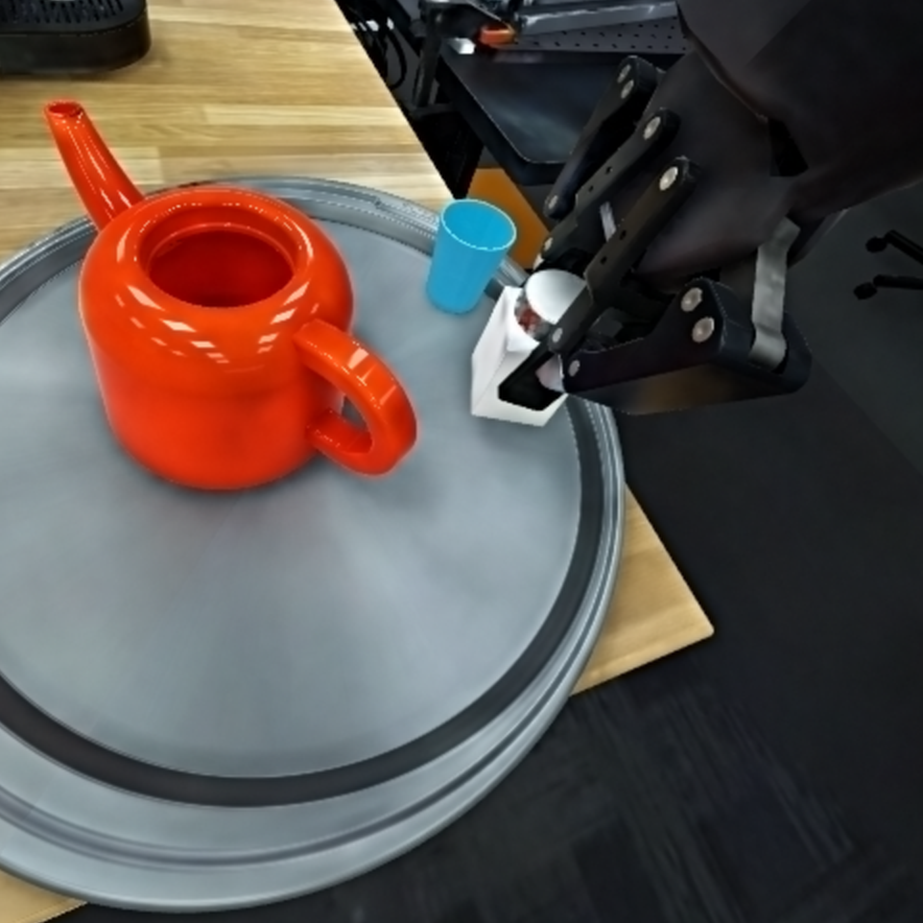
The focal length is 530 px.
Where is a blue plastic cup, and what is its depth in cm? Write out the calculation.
Pixel: (459, 263)
Edge pixels: (460, 312), (483, 201)
Span in the image = √((483 - 460)² + (312 - 201)²) = 113 px
Actual span ≈ 6.2 cm
Depth = focal length × actual span / span in the image = 530 × 6.2 / 113 = 29.1 cm
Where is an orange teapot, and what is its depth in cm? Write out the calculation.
Pixel: (208, 342)
Edge pixels: (82, 323), (341, 256)
Span in the image = √((341 - 82)² + (323 - 256)²) = 268 px
Actual span ≈ 9.3 cm
Depth = focal length × actual span / span in the image = 530 × 9.3 / 268 = 18.4 cm
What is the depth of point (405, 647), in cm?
20.6
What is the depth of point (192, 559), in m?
0.21
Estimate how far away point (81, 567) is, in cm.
20.1
